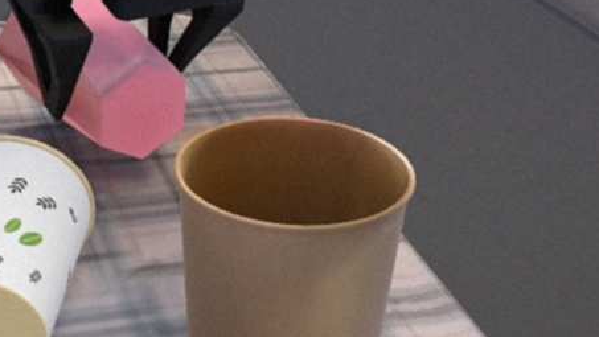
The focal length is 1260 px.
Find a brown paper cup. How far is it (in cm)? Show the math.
Pixel: (302, 283)
Edge pixels: (183, 270), (394, 270)
Size in pixels = 394 - 183 = 211 px
Real size ≈ 7.8 cm
Distance = focal length × real size / size in pixels = 1260 × 7.8 / 211 = 46.6 cm
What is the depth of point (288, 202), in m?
0.520
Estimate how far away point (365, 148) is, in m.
0.499
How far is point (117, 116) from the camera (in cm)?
61.3
